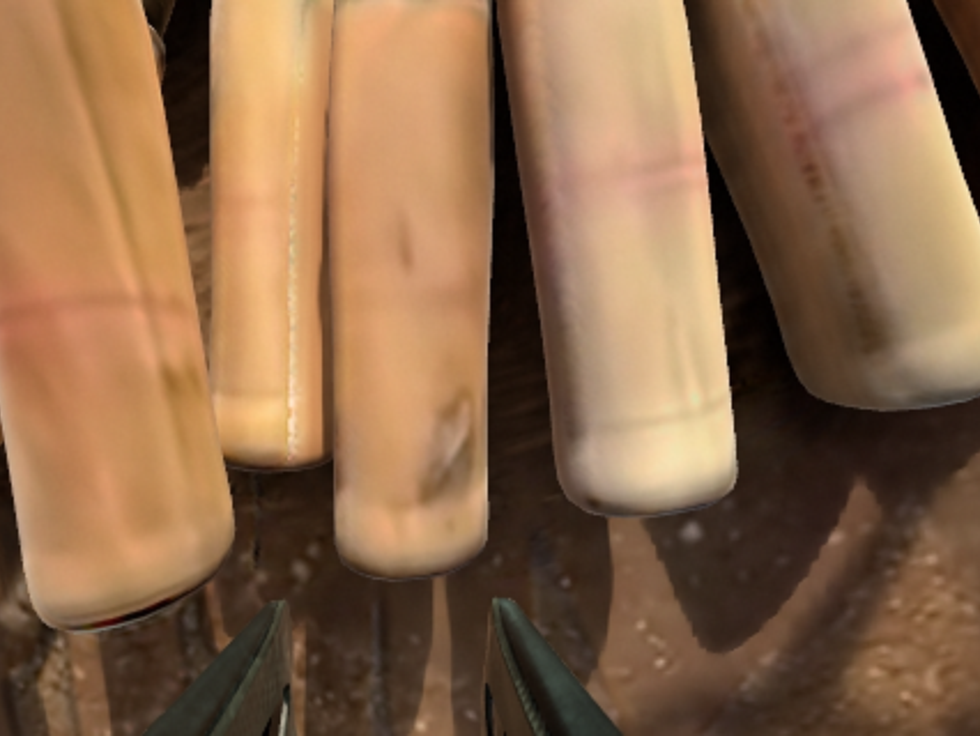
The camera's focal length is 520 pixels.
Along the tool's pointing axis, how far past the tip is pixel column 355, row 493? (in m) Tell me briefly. Around 0.013m forward.
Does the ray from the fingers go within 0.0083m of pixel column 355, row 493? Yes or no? No
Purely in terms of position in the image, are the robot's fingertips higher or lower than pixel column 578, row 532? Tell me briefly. The robot's fingertips are lower in the image.
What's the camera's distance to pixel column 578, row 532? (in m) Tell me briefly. Roughly 0.127m.
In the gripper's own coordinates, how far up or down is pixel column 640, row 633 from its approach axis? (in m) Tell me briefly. You'd move 0.033m down.
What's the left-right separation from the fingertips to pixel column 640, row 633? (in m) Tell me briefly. Roughly 0.061m right for pixel column 640, row 633.
